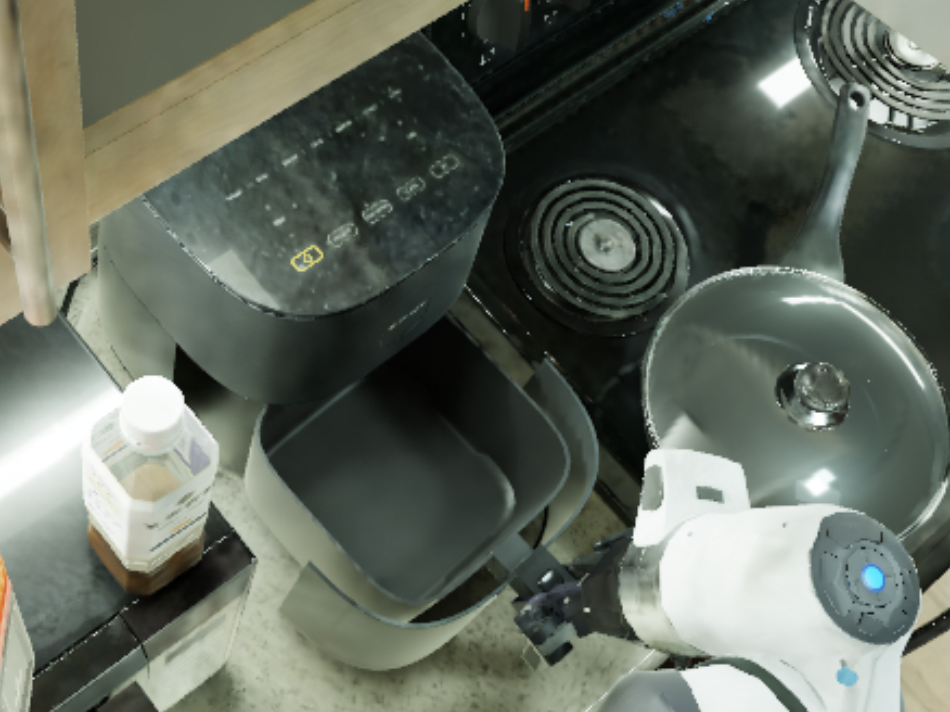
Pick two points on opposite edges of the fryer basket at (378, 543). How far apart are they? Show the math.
Actual span ≈ 26.4 cm
Edges: (292, 556), (585, 409)
Apparent span = √((585 - 292)² + (556 - 409)²) = 328 px
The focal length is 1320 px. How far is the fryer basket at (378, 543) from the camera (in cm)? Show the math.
Depth = focal length × actual span / apparent span = 1320 × 26.4 / 328 = 106.2 cm
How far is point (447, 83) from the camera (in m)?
0.972
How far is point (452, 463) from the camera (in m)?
1.157
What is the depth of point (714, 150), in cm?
129.1
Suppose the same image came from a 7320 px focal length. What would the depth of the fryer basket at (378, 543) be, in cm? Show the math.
Depth = focal length × actual span / apparent span = 7320 × 26.4 / 328 = 589.2 cm
